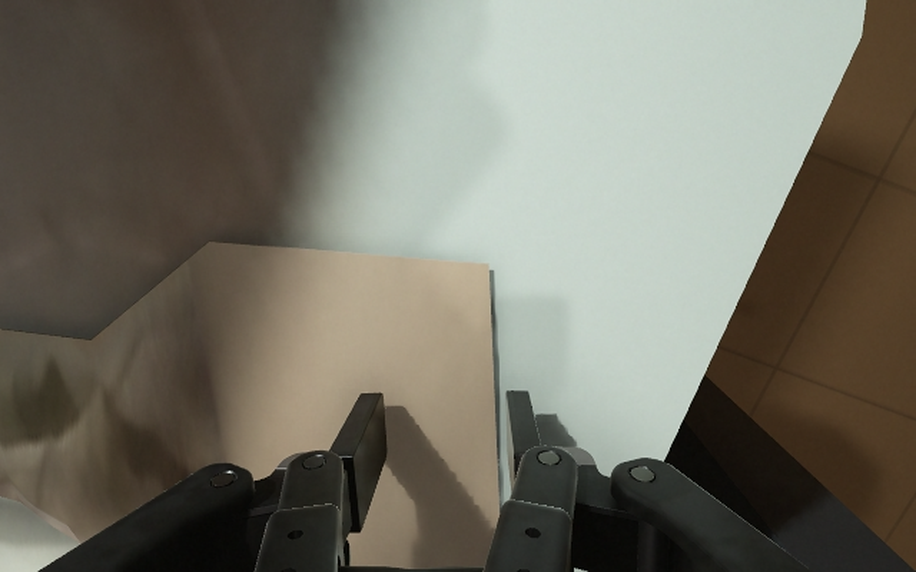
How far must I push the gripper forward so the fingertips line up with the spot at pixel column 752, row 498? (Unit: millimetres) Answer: about 235 millimetres
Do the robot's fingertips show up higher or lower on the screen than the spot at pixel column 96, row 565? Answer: higher
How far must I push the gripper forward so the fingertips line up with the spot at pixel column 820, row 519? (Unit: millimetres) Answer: about 241 millimetres
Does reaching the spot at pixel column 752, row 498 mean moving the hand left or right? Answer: right
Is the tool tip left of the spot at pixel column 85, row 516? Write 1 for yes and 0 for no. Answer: 0
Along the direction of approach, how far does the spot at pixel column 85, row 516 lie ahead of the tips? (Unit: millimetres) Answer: about 5 millimetres
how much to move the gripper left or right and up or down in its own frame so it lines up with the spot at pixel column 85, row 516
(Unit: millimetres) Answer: 126 millimetres left; 42 millimetres down
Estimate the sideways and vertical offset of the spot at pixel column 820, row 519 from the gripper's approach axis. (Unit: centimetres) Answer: 29.2 centimetres right; 20.5 centimetres down
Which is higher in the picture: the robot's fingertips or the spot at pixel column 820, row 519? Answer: the robot's fingertips
